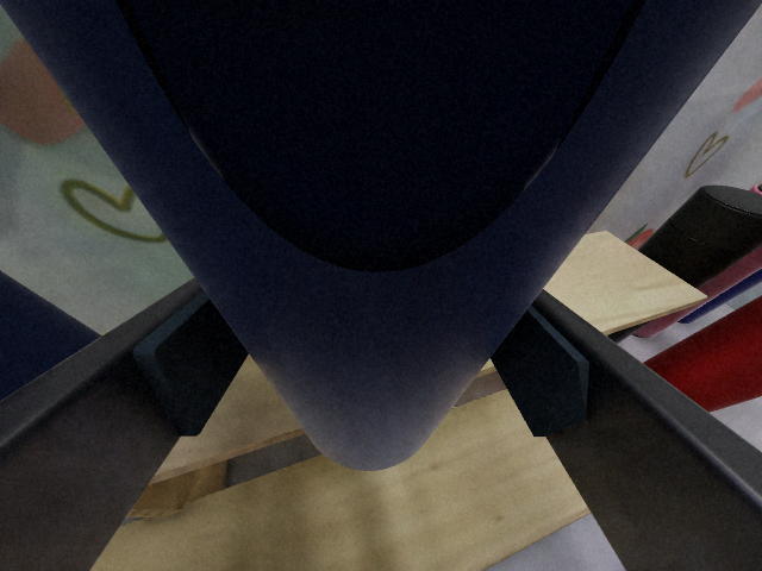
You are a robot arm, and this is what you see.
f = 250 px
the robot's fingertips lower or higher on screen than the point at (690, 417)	Higher.
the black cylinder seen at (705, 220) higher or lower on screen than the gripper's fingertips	Higher.
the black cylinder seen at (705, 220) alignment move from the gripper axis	29.9 centimeters right / 1.8 centimeters down.
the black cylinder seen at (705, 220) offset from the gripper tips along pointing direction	14.7 centimeters.
